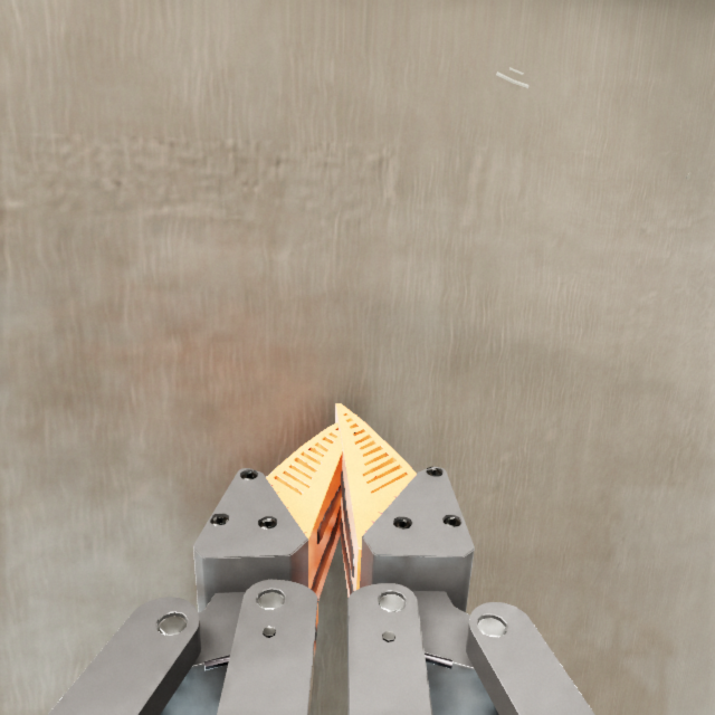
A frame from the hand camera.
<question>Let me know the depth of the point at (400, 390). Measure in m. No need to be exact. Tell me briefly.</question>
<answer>Maybe 0.21 m.</answer>
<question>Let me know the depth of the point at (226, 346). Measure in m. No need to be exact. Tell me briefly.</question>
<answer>Maybe 0.18 m.</answer>
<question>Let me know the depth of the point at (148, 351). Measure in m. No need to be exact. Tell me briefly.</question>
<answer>Maybe 0.17 m.</answer>
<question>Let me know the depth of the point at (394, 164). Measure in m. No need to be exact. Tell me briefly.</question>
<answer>Maybe 0.19 m.</answer>
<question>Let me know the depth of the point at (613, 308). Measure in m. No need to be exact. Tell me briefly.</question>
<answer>Maybe 0.26 m.</answer>
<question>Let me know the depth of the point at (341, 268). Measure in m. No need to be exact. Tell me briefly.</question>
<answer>Maybe 0.19 m.</answer>
